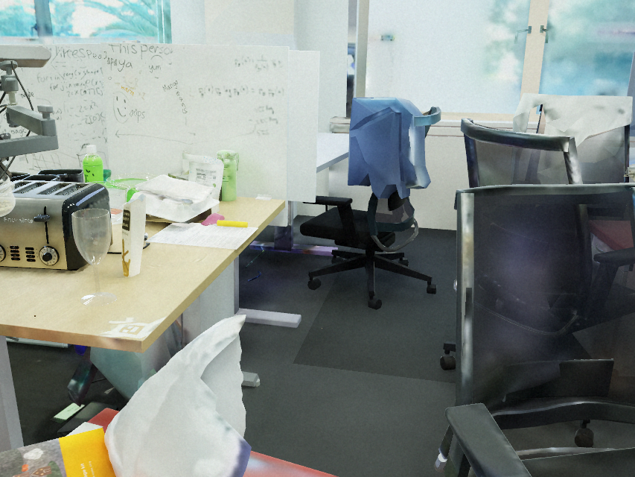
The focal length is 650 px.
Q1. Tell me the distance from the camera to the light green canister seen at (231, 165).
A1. about 2.30 metres

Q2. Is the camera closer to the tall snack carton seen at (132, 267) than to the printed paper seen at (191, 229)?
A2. yes

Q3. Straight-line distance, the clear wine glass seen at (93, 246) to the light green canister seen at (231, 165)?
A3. about 0.96 metres

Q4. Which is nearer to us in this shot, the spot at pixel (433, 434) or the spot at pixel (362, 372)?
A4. the spot at pixel (433, 434)

